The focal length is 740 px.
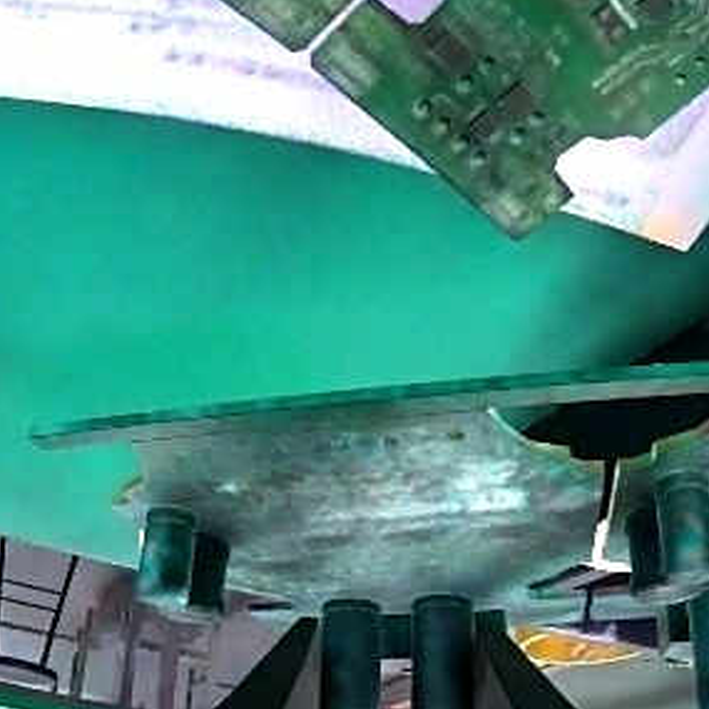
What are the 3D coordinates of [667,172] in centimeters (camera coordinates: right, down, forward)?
(7.6, -4.7, 16.9)

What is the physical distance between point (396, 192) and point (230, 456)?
0.424ft

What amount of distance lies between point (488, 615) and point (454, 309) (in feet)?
0.404

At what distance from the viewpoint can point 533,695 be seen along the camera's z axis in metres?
0.078

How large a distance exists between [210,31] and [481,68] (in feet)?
0.196

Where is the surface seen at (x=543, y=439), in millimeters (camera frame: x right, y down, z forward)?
(69, 30, 263)

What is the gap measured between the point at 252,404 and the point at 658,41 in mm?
108

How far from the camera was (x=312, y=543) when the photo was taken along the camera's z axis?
9.5 centimetres

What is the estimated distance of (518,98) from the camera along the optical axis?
0.129m

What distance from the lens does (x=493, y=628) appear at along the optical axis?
102mm

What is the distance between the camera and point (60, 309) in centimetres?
23.2

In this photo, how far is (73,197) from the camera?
0.194 metres

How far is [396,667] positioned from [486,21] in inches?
4.56

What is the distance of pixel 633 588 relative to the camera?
78 mm

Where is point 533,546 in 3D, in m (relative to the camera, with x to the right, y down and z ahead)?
(0.024, 0.025, 0.093)

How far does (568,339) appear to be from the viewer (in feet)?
0.769

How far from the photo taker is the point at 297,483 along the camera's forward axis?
80 mm

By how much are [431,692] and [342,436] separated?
0.179 ft
